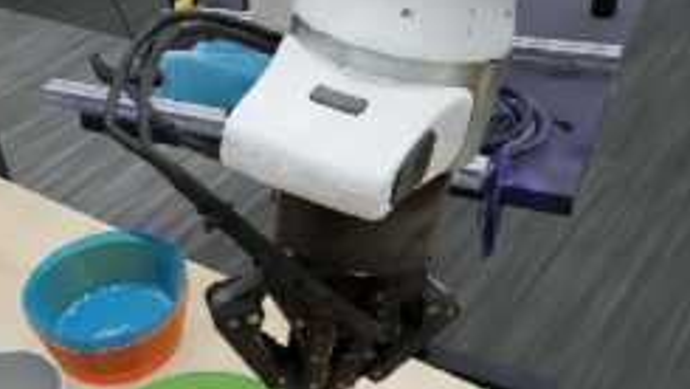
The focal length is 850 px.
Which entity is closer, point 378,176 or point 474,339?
point 378,176

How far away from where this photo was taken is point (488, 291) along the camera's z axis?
2.151 m

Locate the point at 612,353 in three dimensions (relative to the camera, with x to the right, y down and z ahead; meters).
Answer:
(0.570, 0.347, 1.975)

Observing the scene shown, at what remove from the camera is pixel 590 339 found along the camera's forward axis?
2.011m

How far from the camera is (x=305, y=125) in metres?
0.300

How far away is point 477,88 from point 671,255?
2049 millimetres

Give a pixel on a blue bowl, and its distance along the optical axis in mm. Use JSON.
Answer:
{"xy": [133, 277], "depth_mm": 649}

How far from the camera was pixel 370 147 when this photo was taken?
294mm

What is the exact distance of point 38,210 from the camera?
2.490 feet

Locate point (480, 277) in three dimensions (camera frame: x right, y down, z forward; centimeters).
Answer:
(32.6, 20.6, 219.4)

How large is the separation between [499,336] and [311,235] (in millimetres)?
1727

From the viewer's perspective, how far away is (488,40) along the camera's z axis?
0.324 meters

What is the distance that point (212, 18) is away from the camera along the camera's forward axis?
360 mm

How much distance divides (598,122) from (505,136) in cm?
13.1

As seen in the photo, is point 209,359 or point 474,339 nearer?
point 209,359

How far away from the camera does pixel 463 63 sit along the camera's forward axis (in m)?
0.324

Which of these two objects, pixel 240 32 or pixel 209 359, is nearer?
pixel 240 32

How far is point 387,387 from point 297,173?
1.051 ft
